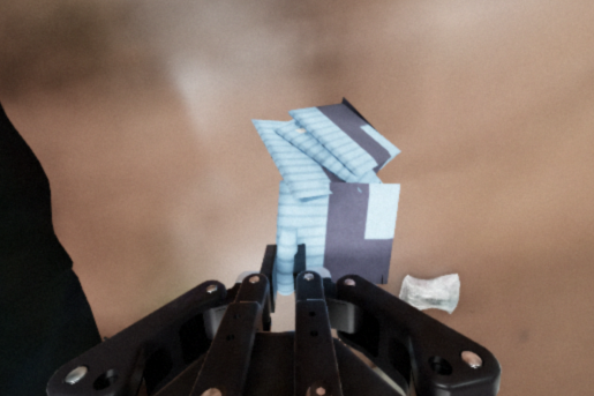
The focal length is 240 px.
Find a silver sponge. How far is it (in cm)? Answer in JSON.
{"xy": [419, 297], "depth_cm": 49.4}
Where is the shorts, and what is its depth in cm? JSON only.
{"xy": [330, 225], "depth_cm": 16.0}
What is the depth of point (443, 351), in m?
0.071
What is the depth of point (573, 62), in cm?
43.1
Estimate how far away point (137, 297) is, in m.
0.518
